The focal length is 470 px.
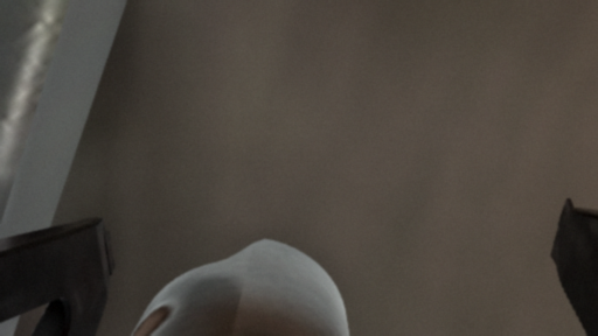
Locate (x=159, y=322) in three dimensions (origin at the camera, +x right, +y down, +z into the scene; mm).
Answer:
(-32, 36, 108)

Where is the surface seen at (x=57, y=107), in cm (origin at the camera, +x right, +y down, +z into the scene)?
(-5.9, -1.5, 11.5)

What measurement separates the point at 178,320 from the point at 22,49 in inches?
2.67

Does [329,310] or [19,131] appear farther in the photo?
[329,310]

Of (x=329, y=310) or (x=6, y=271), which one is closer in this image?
(x=6, y=271)

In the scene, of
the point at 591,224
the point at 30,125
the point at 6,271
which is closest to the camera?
the point at 6,271

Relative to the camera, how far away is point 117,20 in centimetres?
12.7

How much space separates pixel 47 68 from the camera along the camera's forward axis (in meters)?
0.102

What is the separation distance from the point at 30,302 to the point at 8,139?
5.3 centimetres

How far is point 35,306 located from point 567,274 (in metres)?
0.095

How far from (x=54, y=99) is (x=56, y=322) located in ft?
0.180

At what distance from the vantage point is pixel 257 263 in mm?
129

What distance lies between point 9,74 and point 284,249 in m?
0.084

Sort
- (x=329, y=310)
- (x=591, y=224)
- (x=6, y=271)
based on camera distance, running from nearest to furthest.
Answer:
1. (x=6, y=271)
2. (x=591, y=224)
3. (x=329, y=310)

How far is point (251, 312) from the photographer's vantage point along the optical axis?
106 mm

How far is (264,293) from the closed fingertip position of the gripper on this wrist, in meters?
0.029

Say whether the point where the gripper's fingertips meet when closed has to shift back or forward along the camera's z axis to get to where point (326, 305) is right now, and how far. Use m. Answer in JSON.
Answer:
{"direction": "forward", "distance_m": 0.030}

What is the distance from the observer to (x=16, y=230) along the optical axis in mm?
122

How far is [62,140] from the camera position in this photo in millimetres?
126

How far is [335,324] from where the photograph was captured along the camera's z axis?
12.3 centimetres

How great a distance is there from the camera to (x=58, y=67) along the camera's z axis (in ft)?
0.350

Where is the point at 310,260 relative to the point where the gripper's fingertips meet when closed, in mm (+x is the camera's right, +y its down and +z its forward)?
(-4, 14, 48)

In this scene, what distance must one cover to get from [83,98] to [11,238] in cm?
6.6

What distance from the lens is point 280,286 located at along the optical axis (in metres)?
0.120

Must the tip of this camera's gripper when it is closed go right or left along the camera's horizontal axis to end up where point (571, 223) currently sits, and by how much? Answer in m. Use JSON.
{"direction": "right", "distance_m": 0.046}

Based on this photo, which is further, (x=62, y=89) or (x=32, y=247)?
(x=62, y=89)

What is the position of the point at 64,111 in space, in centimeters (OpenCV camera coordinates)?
(-6.0, -1.4, 12.0)
